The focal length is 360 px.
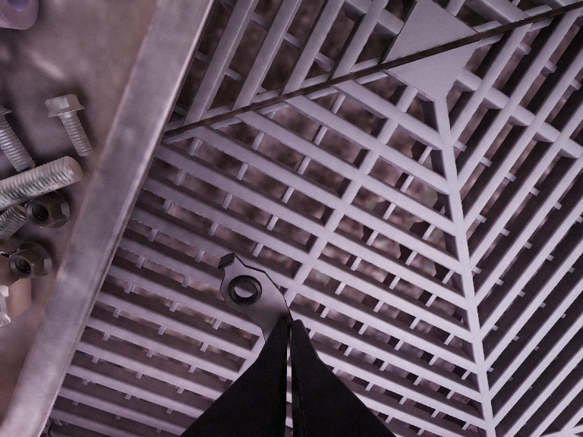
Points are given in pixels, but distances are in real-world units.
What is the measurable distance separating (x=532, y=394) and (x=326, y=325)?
11.6cm

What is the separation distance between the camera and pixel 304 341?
0.099m

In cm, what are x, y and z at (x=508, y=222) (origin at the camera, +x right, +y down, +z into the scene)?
(10.0, 0.2, 16.6)

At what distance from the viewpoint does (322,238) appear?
0.143 m

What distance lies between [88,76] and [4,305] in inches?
3.29

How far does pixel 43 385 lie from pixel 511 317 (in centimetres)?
18.7

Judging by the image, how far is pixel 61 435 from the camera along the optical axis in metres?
0.164

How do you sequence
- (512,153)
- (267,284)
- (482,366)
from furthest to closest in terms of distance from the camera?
(482,366), (512,153), (267,284)

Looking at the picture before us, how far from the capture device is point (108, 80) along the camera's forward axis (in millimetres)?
118

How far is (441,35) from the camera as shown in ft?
0.405

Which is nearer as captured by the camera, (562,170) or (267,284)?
(267,284)

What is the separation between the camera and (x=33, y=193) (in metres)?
0.118

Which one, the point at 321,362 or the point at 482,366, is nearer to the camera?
the point at 321,362

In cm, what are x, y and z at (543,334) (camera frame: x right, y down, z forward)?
(11.6, 5.4, 16.6)

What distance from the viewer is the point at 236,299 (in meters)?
0.114

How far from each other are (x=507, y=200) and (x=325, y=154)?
78 mm

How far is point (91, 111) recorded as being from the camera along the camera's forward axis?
12.1cm
